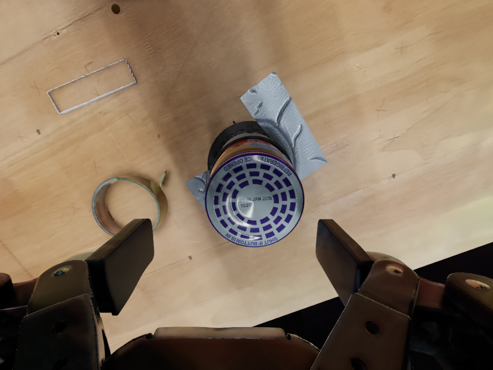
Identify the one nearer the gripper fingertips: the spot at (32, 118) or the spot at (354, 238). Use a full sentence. The fingertips lie closer to one of the spot at (32, 118) and the spot at (354, 238): the spot at (354, 238).
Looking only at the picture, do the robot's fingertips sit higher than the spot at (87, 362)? Yes.
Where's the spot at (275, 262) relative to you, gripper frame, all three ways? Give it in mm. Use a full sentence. Reaching the spot at (275, 262) means the fingers travel 47 mm to the right, 136 mm down and 150 mm forward.
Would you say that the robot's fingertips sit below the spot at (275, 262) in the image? No.
